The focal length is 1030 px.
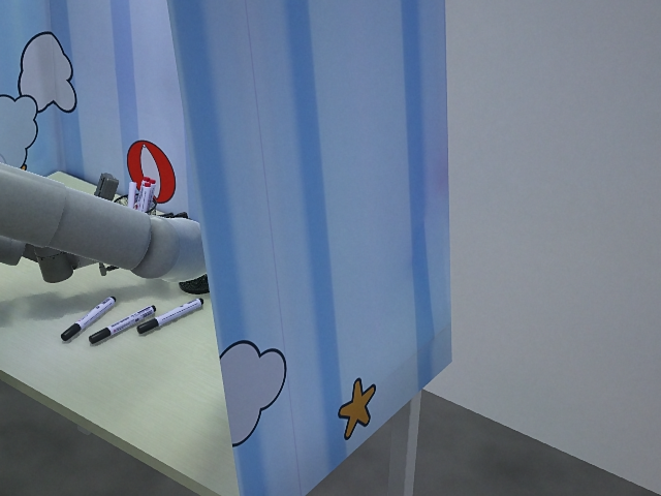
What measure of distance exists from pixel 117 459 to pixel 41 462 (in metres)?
0.193

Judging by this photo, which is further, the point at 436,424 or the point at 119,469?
the point at 436,424

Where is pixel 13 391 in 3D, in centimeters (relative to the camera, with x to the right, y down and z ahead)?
(-89.6, 40.5, 290.2)

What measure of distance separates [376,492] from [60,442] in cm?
84.9

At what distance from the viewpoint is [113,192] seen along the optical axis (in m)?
1.876

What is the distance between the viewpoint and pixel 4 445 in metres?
2.706

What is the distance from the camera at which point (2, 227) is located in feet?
4.268

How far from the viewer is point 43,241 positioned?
1330 mm

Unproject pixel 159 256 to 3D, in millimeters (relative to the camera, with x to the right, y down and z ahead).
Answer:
(-232, 12, 1392)

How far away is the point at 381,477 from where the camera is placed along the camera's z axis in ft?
8.639

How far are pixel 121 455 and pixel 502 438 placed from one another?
101.7 cm

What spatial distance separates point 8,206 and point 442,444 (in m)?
1.721

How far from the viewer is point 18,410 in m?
2.829

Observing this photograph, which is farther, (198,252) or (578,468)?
(578,468)

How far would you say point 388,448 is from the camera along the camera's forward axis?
107.39 inches

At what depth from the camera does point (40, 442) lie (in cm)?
271.9

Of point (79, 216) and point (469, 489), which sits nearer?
point (79, 216)

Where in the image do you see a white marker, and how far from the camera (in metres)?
(126, 322), 1.896 metres
